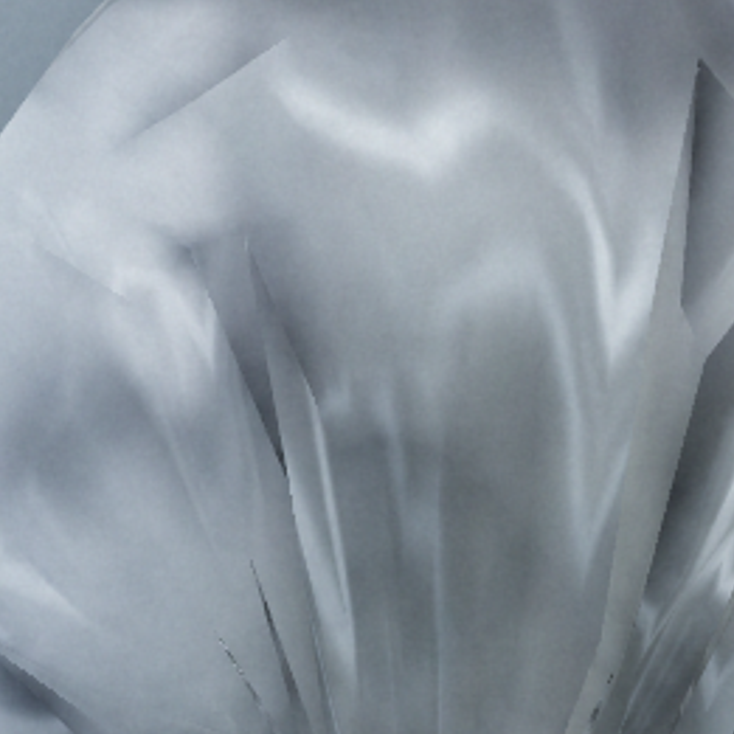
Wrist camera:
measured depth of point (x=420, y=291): 3 inches
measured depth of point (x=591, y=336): 3 inches
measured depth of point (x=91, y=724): 4 inches
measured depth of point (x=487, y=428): 3 inches
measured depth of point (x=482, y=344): 3 inches
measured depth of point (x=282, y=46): 3 inches
